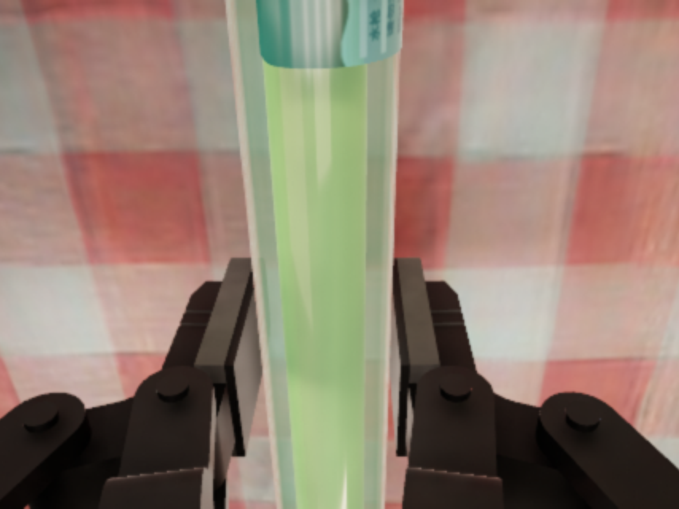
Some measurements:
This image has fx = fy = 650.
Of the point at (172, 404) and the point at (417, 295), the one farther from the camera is the point at (417, 295).
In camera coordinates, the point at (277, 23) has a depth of 3.6 inches.
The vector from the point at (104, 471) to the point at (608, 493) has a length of 2.8 inches.
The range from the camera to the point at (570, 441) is 3.6 inches.
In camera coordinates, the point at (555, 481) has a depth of 3.7 inches.
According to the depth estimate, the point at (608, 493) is 3.3 inches from the camera.
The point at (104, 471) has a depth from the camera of 3.9 inches.
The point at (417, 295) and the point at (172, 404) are 2.0 inches apart.
